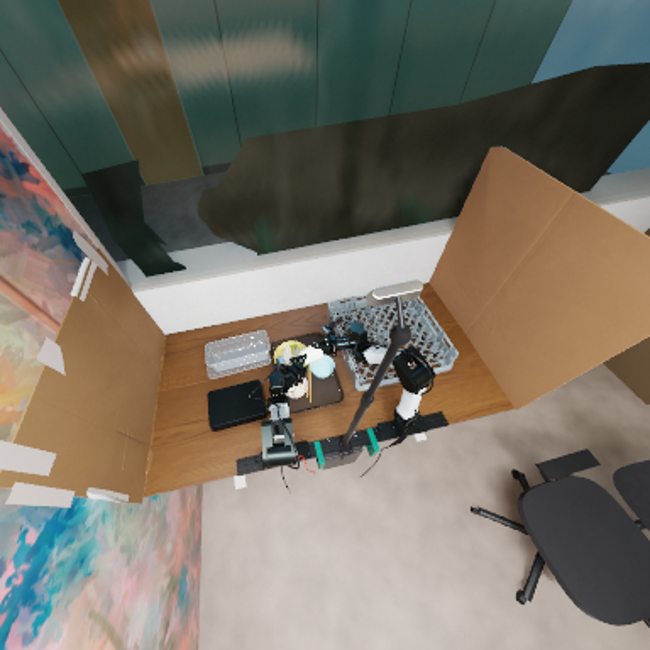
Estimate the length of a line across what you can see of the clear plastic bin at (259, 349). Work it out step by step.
True size ≈ 33.5 cm
Opposite edges: (205, 359), (269, 344)
Apparent size = sqrt((269 - 205)^2 + (359 - 344)^2) = 66 px
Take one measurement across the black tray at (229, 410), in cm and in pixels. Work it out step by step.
True size ≈ 18.0 cm
Opposite edges: (231, 386), (240, 424)
Apparent size = sqrt((240 - 231)^2 + (424 - 386)^2) = 39 px
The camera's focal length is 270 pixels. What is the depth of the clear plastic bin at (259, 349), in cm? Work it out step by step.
Depth = focal length * true size / apparent size = 270 * 33.5 / 66 = 137.0 cm
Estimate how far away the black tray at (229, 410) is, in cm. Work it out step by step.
Depth = focal length * true size / apparent size = 270 * 18.0 / 39 = 124.6 cm
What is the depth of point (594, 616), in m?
1.060
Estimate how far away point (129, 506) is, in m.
0.994
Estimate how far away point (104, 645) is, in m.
0.779
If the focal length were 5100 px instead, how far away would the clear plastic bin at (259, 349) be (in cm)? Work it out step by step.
Depth = focal length * true size / apparent size = 5100 * 33.5 / 66 = 2588.6 cm
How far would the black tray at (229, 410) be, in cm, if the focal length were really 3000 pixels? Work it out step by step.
Depth = focal length * true size / apparent size = 3000 * 18.0 / 39 = 1384.6 cm
